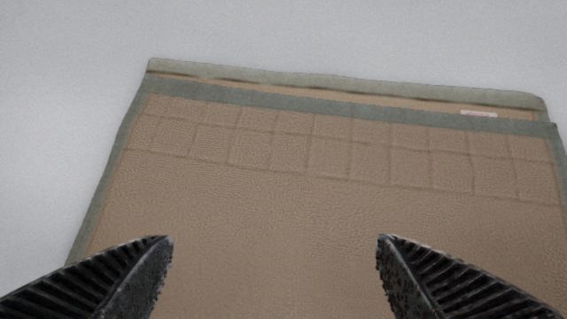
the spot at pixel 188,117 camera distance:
37.4 centimeters.
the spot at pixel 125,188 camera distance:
33.4 centimeters.
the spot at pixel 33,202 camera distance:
34.2 centimeters.
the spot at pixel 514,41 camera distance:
43.0 centimeters.
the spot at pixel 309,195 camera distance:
33.3 centimeters.
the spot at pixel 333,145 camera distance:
35.5 centimeters.
